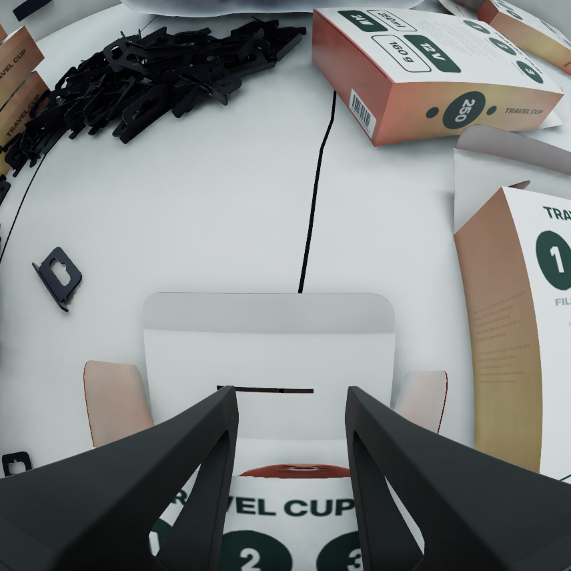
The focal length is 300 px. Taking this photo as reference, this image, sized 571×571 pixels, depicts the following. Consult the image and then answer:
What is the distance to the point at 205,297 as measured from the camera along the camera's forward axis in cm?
12.0

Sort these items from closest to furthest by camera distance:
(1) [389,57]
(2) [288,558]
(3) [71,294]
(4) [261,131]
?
(2) [288,558] < (1) [389,57] < (3) [71,294] < (4) [261,131]

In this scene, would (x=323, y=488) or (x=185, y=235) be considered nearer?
(x=323, y=488)

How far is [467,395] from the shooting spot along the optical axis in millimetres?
127

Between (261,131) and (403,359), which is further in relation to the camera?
(261,131)

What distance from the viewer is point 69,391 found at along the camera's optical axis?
136 mm

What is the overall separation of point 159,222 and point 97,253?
4.7 cm

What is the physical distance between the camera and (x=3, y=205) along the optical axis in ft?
0.607

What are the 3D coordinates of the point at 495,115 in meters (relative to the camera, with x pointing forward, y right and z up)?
(0.157, 0.157, 0.130)

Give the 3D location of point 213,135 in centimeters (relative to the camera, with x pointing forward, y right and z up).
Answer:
(18.2, -5.0, 10.4)

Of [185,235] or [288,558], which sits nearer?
[288,558]

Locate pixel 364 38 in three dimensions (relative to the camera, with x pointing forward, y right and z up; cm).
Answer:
(13.6, 4.8, 15.7)

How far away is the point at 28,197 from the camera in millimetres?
183

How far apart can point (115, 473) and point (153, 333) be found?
10.4cm

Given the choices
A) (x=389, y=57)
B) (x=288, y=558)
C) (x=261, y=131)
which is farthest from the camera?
(x=261, y=131)

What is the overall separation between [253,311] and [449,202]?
13.6 centimetres

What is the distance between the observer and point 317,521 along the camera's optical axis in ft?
0.234

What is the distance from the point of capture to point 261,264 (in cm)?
15.2

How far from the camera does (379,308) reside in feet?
0.387

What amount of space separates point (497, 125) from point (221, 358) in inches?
10.23

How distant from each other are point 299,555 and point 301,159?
0.643 feet

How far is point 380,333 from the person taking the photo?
0.402 ft

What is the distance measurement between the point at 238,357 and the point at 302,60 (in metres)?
0.245
